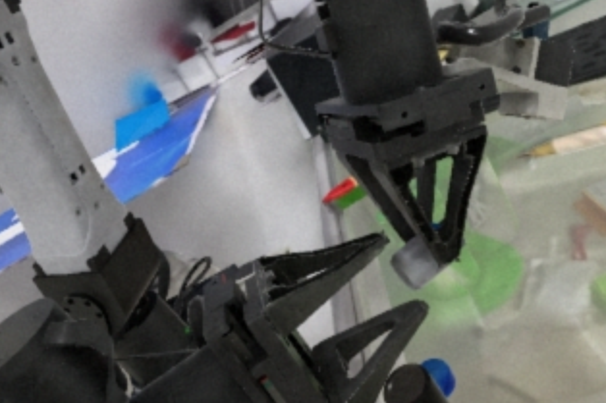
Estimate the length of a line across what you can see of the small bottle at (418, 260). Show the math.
Physical size ~ 2.4 cm
Edge pixels: (405, 244), (433, 278)
Size in the image = sqrt((433 - 405)**2 + (278 - 244)**2) = 44 px
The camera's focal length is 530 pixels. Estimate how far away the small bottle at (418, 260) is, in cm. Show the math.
Depth = focal length * physical size / size in the image = 530 * 2.4 / 44 = 28.9 cm
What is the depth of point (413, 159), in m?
0.259
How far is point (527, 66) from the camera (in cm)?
29.8
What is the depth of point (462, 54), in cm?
30.3
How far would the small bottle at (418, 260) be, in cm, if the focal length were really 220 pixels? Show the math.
Depth = focal length * physical size / size in the image = 220 * 2.4 / 44 = 12.0 cm
